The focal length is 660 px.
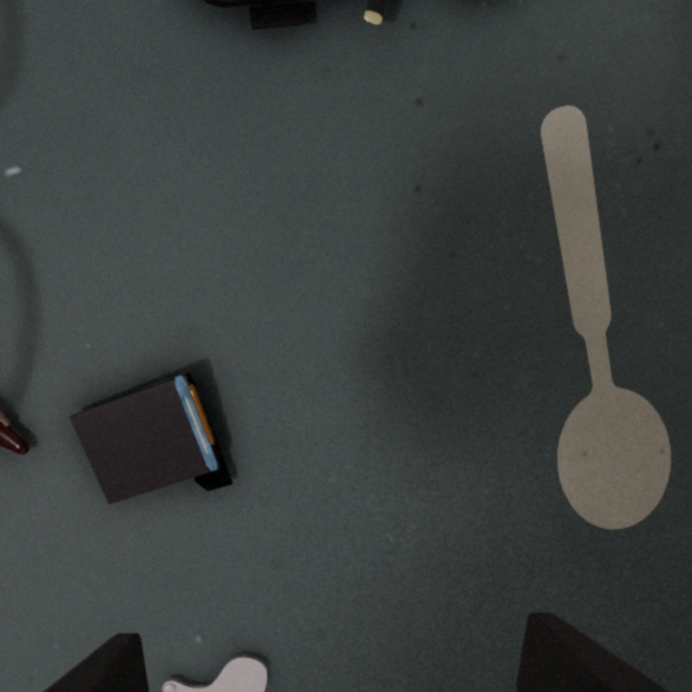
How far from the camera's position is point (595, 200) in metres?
0.168

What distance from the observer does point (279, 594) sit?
6.97 inches

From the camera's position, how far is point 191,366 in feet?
0.544

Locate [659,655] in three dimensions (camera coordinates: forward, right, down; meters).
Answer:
(0.190, 0.093, 0.093)

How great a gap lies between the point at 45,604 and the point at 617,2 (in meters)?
0.205

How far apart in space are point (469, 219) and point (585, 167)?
0.030 m

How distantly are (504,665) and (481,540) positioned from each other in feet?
0.137

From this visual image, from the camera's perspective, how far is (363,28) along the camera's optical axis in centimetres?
15.8

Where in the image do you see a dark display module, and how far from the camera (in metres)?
(155, 429), 0.161 metres

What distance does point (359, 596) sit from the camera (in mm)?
179

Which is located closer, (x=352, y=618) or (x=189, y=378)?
(x=189, y=378)

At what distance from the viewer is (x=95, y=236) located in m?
0.160

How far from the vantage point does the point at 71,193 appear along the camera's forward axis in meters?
0.158

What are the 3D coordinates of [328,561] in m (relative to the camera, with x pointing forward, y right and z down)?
(0.177, -0.005, 0.060)

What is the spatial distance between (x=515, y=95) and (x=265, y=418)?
0.097 meters

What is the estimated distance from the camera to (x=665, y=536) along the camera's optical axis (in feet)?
0.602
